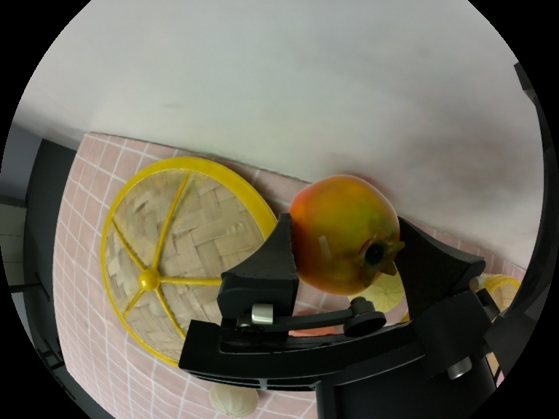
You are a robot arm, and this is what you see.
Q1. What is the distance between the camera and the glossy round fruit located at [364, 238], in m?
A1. Approximately 0.086 meters

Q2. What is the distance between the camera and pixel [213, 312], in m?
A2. Approximately 0.131 meters

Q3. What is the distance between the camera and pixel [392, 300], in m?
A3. Approximately 0.119 meters

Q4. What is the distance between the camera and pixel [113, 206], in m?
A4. Approximately 0.157 meters

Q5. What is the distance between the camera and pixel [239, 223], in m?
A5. Approximately 0.146 meters

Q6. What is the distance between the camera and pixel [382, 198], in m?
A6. Approximately 0.098 meters

